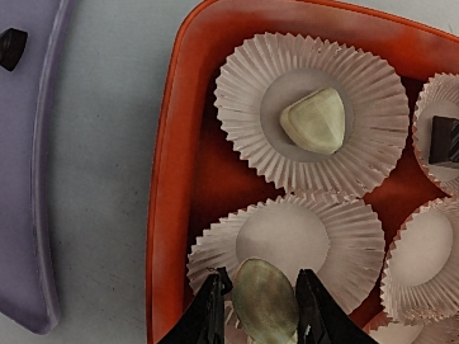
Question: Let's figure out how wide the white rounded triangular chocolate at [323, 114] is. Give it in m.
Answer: 0.027 metres

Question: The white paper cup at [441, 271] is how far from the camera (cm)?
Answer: 12.1 centimetres

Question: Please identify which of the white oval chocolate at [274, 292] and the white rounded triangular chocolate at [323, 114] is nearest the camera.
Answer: The white oval chocolate

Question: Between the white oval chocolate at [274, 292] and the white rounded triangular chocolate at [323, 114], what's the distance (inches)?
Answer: 2.8 inches

